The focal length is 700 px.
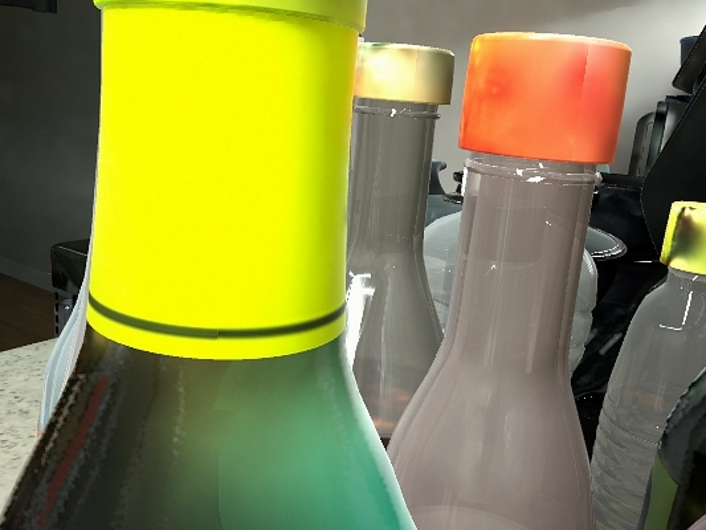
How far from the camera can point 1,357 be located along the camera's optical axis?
0.579 metres

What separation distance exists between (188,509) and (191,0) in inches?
2.01

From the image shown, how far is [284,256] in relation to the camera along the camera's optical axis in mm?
75

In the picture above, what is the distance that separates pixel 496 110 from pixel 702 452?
11.1 centimetres

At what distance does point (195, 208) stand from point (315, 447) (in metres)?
0.030

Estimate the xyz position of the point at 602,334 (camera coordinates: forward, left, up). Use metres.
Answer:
(0.614, -0.215, -0.060)

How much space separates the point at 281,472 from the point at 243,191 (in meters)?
0.031

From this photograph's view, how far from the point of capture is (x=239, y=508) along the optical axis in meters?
0.074

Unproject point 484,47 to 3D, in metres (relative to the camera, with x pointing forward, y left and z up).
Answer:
(0.126, -0.023, 0.039)

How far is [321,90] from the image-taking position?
0.074m

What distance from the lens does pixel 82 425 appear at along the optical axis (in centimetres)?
7.8

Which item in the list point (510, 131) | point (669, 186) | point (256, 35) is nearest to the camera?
point (256, 35)

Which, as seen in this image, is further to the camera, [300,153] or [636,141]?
[636,141]

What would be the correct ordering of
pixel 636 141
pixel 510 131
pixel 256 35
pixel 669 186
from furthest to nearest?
pixel 636 141 → pixel 669 186 → pixel 510 131 → pixel 256 35

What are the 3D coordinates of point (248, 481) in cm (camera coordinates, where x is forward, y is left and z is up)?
(7.5, 1.1, -2.3)

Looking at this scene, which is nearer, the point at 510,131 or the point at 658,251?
the point at 510,131

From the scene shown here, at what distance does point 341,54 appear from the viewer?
0.076 meters

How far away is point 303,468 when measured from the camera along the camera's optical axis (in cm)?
7.8

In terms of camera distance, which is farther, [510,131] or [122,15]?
[510,131]

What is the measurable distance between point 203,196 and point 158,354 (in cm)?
1.8

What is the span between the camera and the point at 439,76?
0.181 meters

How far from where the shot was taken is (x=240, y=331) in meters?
0.074
